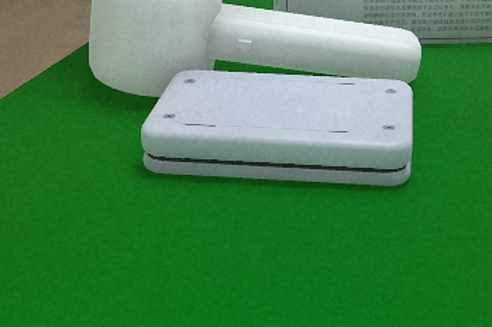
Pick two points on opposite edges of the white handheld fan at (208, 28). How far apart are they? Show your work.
Real span ≈ 15.2 cm
Opposite edges: (90, 21), (419, 43)
Apparent span = √((419 - 90)² + (43 - 21)²) = 330 px
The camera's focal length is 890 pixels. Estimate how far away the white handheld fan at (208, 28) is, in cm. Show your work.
Depth = focal length · real span / apparent span = 890 · 15.2 / 330 = 41.0 cm
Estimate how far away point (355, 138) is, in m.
0.34
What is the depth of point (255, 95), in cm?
37.9
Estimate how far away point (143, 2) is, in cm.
38.8
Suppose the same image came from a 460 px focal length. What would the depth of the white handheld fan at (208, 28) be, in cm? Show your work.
Depth = focal length · real span / apparent span = 460 · 15.2 / 330 = 21.2 cm
